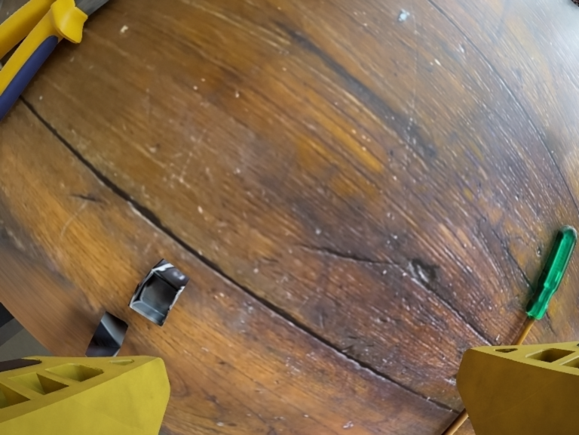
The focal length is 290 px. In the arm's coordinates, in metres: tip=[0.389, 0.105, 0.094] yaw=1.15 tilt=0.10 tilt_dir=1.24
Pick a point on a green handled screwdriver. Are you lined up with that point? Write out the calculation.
Green handled screwdriver: at (543, 293)
Going straight down, the gripper lands at: (293, 289)
Error right in the picture ≈ 0.180 m
Error up in the picture ≈ -0.019 m
Picture right, in the arm's axes = (cos(yaw), sin(yaw)) = (cos(1.15), sin(1.15)) = (0.408, 0.913)
Picture up, in the arm's axes = (-sin(yaw), cos(yaw)) = (-0.913, 0.408)
Move = error right × picture right + error up × picture up = 0.180 × (0.408, 0.913) + (-0.019) × (-0.913, 0.408) = (0.091, 0.157) m
New position = tip + move = (0.389, 0.105) + (0.091, 0.157) = (0.480, 0.262) m
Distance to move = √(0.091² + 0.157²) = 0.181 m
Lined up (within 0.02 m)? 0.181 ≥ 0.02, so no
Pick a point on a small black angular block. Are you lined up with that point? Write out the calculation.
Small black angular block: at (166, 291)
Going straight down, the gripper lands at: (293, 289)
Error right in the picture ≈ -0.063 m
Error up in the picture ≈ 0.000 m
Picture right, in the arm's axes = (cos(yaw), sin(yaw)) = (cos(1.15), sin(1.15)) = (0.408, 0.913)
Picture up, in the arm's axes = (-sin(yaw), cos(yaw)) = (-0.913, 0.408)
Move = error right × picture right + error up × picture up = -0.063 × (0.408, 0.913) + 0.000 × (-0.913, 0.408) = (-0.026, -0.058) m
New position = tip + move = (0.389, 0.105) + (-0.026, -0.058) = (0.363, 0.047) m
Distance to move = √((-0.026)² + (-0.058)²) = 0.064 m
Lined up (within 0.02 m)? 0.064 ≥ 0.02, so no
